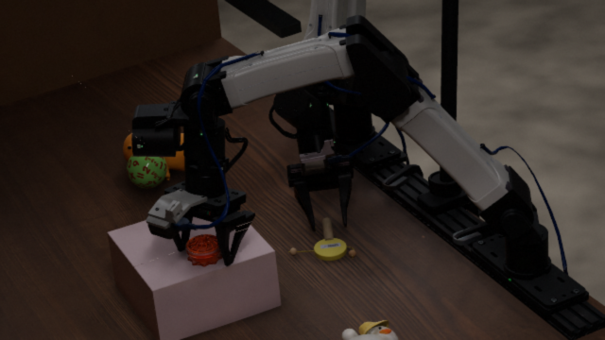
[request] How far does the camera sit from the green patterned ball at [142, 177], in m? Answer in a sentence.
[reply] That's 2.75 metres.
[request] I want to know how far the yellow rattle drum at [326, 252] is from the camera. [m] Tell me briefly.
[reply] Estimated at 2.54 metres.
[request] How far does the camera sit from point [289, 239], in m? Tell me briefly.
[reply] Roughly 2.60 metres from the viewpoint.
